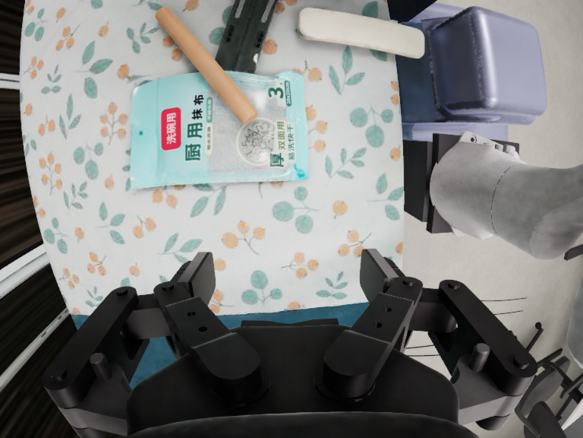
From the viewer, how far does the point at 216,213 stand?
0.440 meters

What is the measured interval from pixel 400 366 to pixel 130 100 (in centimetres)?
47.9

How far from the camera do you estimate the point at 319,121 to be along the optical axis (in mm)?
410

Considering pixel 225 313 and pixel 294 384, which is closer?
pixel 294 384

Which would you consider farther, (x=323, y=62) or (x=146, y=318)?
(x=323, y=62)

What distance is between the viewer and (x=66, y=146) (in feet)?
1.267

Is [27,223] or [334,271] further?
[27,223]

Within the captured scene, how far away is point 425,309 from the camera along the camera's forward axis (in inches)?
3.94

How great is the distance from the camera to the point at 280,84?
382mm

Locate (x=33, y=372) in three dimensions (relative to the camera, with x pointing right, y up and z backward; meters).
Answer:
(-0.920, -0.547, -0.618)

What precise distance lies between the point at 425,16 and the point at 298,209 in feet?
2.468

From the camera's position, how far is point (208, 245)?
1.489 ft

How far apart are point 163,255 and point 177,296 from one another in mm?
398

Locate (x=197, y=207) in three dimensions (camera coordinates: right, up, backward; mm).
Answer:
(-147, 17, -435)

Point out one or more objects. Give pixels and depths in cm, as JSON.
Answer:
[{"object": "brown wooden stick", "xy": [191, 42], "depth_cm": 33.0}]

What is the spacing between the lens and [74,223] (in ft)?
1.397

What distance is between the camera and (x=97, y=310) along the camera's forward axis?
0.083 m

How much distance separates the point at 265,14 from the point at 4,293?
2.565 ft
